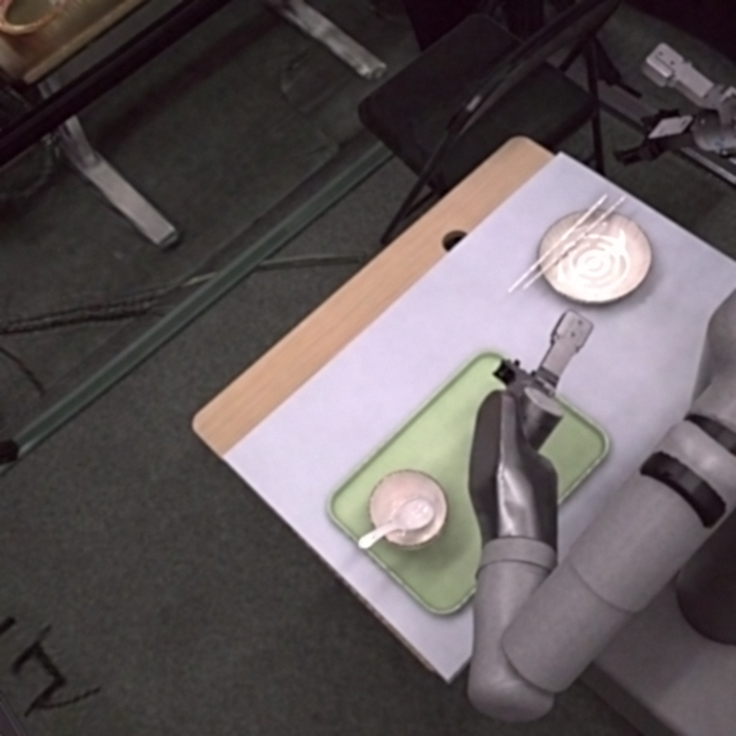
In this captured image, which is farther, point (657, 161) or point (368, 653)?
point (657, 161)

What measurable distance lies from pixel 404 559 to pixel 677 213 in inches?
53.21

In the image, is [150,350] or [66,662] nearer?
[66,662]

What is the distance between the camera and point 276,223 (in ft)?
8.768

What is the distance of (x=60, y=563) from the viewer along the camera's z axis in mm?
2308

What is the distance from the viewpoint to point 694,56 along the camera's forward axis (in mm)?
2705

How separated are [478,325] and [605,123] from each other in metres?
1.189

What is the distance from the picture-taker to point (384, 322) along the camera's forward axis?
171.8 centimetres

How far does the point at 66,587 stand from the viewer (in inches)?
89.67

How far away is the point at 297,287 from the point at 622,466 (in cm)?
121.9

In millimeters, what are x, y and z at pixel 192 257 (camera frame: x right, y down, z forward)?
(-452, -284, 2667)

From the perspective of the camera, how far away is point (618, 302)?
1666 millimetres

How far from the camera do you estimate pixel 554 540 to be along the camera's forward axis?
1153 millimetres

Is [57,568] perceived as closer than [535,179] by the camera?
No

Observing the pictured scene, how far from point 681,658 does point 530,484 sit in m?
0.738

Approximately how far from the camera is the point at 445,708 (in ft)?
6.615

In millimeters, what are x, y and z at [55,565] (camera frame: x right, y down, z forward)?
(-696, 440, 2308)

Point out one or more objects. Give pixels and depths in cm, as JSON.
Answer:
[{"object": "folding chair", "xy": [434, 98], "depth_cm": 220.0}, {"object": "white soup spoon", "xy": [409, 516], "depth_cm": 152.4}]
